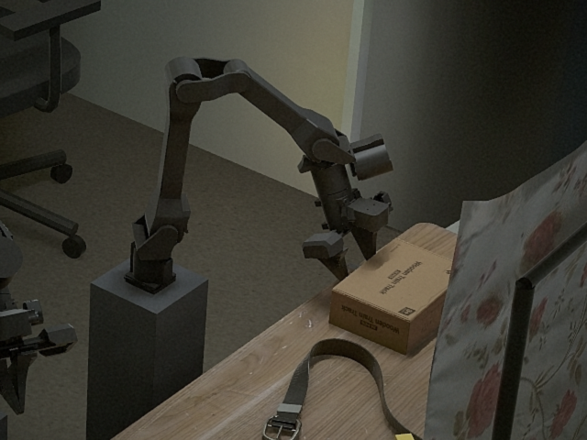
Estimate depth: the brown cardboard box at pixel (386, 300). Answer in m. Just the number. 3.31
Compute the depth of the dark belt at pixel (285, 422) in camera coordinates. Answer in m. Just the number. 3.10
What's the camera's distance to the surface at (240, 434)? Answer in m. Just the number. 3.09
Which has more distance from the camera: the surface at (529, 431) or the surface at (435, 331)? surface at (435, 331)
